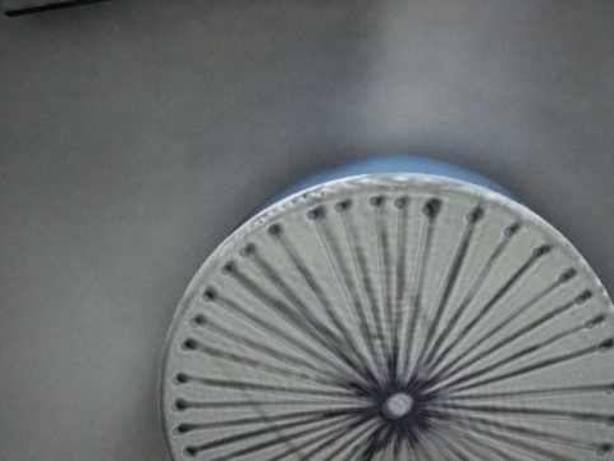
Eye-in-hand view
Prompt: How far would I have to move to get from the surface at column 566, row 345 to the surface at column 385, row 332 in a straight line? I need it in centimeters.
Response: 3.8 cm

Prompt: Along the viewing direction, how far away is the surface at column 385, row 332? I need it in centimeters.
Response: 20.1 cm

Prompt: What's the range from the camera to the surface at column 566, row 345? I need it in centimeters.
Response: 20.0 cm

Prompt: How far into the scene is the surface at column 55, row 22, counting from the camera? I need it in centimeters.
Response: 21.7 cm

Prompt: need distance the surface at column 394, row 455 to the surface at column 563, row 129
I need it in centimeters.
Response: 8.5 cm

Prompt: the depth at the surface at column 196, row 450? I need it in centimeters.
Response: 21.0 cm

